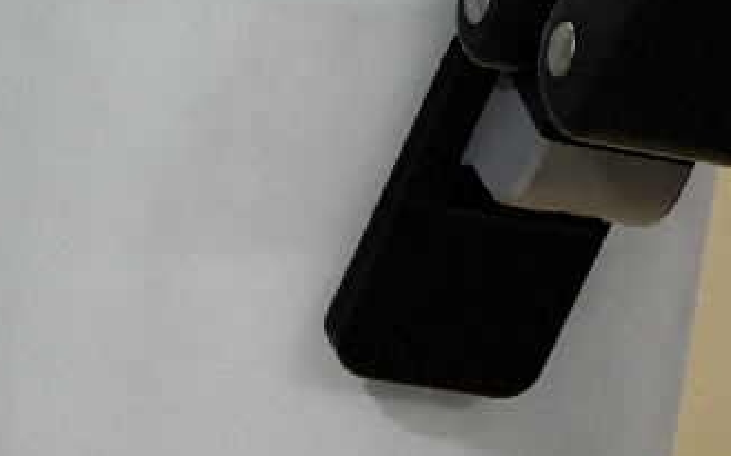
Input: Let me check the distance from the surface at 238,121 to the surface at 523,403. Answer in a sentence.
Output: The surface at 523,403 lies at a distance from the surface at 238,121 of about 2 in.
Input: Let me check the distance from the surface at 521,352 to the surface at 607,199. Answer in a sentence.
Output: The surface at 607,199 lies at a distance from the surface at 521,352 of about 1 in.
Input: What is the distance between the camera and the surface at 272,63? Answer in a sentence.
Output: The distance from the camera to the surface at 272,63 is 17 in.
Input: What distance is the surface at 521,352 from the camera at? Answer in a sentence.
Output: The z-distance from the camera to the surface at 521,352 is 17 in.
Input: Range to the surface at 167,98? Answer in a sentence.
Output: The estimated depth of the surface at 167,98 from the camera is 17 in.
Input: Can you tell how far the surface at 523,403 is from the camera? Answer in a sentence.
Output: Seen from the camera, the surface at 523,403 lies at a depth of 18 in.
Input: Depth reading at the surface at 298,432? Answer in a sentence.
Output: The distance from the camera to the surface at 298,432 is 18 in.
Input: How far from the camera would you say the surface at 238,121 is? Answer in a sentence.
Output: By my estimate, the surface at 238,121 is 17 in from the camera.
